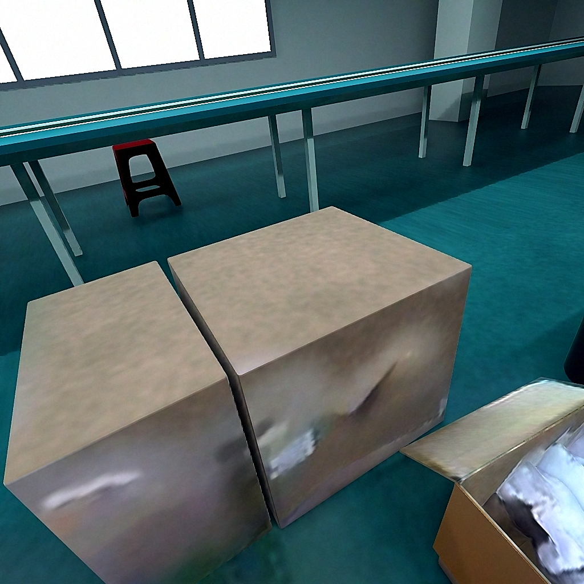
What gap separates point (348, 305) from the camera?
591mm

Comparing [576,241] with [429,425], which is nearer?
[429,425]

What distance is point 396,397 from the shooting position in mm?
726

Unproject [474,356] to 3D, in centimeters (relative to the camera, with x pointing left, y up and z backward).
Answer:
(-55.2, -19.6, -106.3)

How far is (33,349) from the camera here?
0.590 m

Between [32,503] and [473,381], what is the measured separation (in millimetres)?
997

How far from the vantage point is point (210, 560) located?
65.9 cm

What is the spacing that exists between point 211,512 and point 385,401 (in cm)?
37.7

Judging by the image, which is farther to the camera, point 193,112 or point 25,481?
point 193,112

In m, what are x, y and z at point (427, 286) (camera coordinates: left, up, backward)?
(-0.236, 0.010, -0.615)

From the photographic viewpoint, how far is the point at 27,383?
52.1 cm

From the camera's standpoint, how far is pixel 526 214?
1.855 meters

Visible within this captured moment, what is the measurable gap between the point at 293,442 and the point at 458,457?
0.871 feet

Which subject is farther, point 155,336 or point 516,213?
point 516,213

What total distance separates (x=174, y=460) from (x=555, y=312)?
1271 mm

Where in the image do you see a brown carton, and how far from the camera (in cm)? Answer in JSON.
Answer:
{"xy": [530, 420], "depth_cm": 58.4}

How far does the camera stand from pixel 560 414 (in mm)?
570

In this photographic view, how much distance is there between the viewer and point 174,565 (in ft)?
1.996
